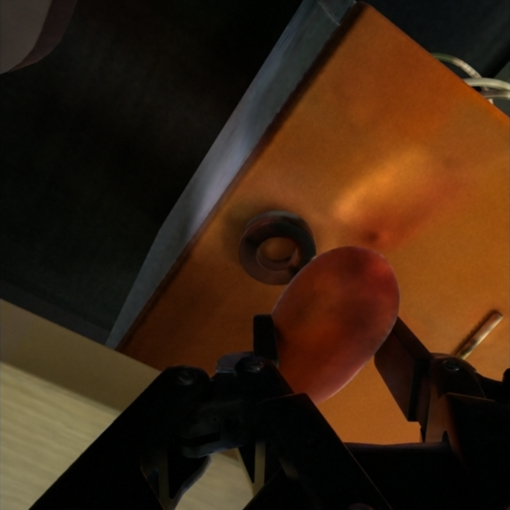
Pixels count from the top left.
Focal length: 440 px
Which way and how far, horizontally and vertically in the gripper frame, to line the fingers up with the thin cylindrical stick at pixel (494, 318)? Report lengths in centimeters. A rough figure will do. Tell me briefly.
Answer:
Move 21 cm to the right and 9 cm down.
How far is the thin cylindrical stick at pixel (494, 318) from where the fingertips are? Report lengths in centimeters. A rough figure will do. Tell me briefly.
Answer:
31 cm, roughly.
